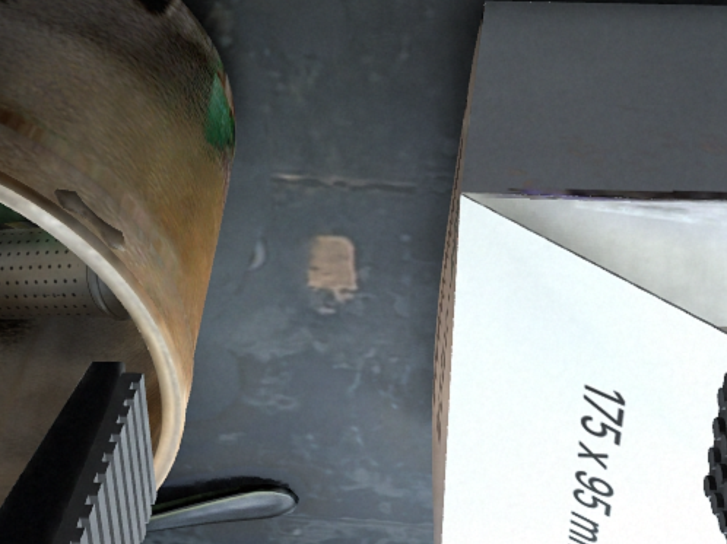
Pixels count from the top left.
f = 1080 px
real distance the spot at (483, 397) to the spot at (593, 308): 2.1 inches
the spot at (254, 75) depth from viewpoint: 14.1 inches
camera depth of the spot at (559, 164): 10.5 inches
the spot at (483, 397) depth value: 11.4 inches
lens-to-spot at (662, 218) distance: 10.2 inches
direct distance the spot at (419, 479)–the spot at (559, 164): 9.6 inches
